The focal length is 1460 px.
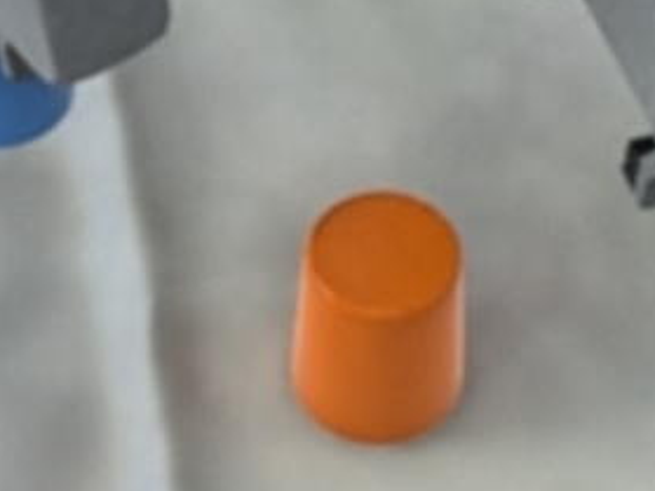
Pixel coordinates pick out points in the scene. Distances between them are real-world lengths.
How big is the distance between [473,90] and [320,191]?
0.086m

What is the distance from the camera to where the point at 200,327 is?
56.4 centimetres

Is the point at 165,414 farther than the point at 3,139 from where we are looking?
Yes

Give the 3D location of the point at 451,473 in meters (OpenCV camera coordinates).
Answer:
(0.045, 0.083, 0.530)

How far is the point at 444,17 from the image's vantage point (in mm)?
660

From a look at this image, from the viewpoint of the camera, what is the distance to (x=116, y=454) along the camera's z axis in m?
0.533

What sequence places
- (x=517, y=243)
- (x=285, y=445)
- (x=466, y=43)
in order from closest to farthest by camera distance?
(x=285, y=445) → (x=517, y=243) → (x=466, y=43)

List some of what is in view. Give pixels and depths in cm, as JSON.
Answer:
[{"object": "orange cup", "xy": [367, 290], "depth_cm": 48.1}]

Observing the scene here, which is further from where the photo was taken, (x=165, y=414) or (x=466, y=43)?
(x=466, y=43)

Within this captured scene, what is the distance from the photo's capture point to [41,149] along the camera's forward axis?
2.013ft

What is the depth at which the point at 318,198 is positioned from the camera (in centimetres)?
60.1

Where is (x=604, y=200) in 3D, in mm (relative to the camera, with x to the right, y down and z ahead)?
(115, -18, 601)

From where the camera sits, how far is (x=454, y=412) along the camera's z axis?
1.785ft

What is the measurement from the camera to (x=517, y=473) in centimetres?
53.0

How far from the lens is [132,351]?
21.80 inches

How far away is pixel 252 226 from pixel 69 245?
72 mm

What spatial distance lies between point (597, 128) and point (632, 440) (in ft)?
0.493

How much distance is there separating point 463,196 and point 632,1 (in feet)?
0.757
